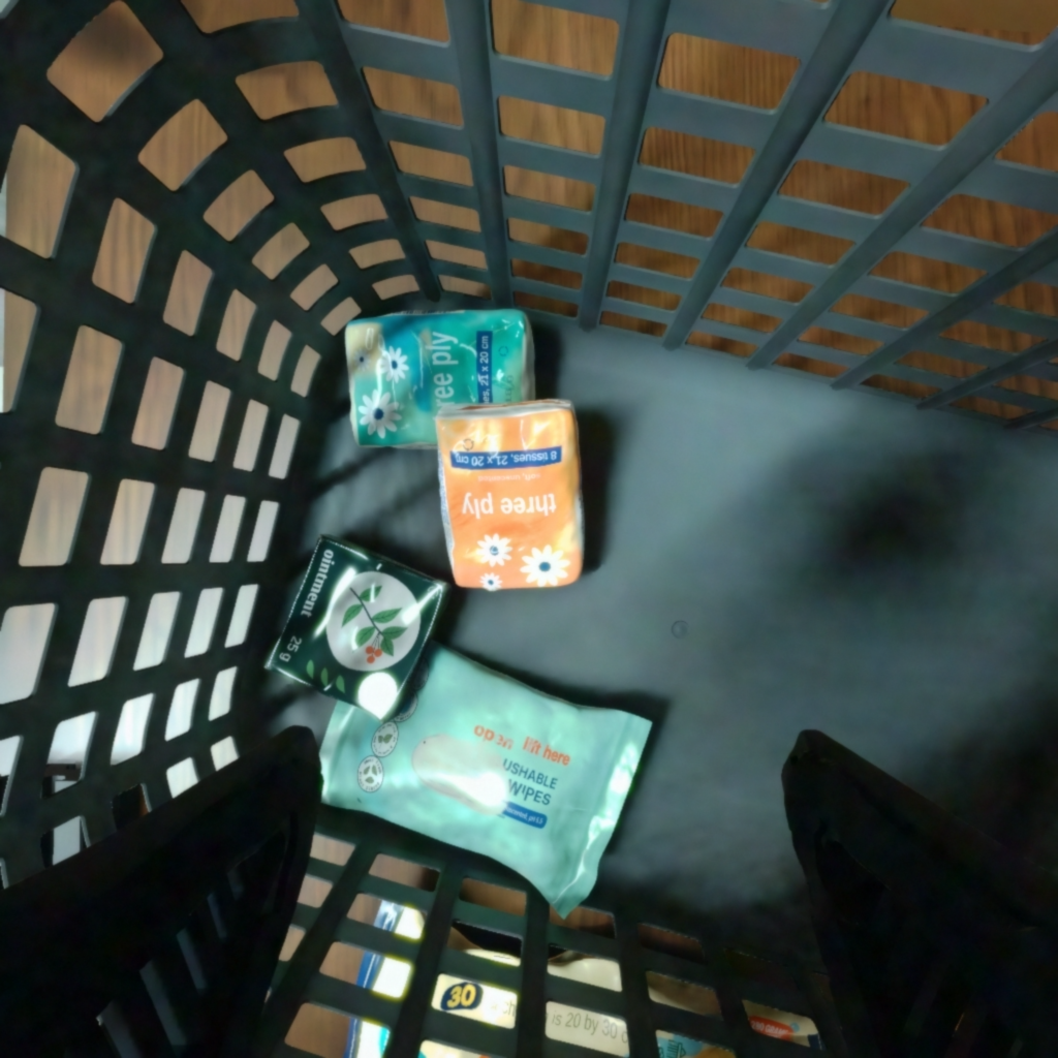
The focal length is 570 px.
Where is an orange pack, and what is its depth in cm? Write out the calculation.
Position in the image: (501, 522)
Edges: (505, 402), (517, 587)
Size in pixels = sqrt((517 - 505)^2 + (587 - 402)^2) = 185 px
Real size: about 7.4 cm
Distance = focal length * real size / size in pixels = 570 * 7.4 / 185 = 22.8 cm
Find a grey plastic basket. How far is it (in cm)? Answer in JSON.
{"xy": [891, 573], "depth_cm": 25.1}
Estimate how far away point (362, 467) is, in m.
0.26
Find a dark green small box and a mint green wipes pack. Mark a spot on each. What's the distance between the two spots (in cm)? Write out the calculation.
Dark green small box: pixel (378, 633), depth: about 23.7 cm
Mint green wipes pack: pixel (549, 785), depth: about 22.2 cm
Offset in the image plane: about 9.0 cm
Depth offset = 23.7 - 22.2 = 1.5 cm
Total distance = sqrt(offset in the image plane^2 + depth offset^2) = sqrt(9.0^2 + 1.5^2) = 9.1 cm
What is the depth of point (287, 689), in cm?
25.8
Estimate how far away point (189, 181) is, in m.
0.15
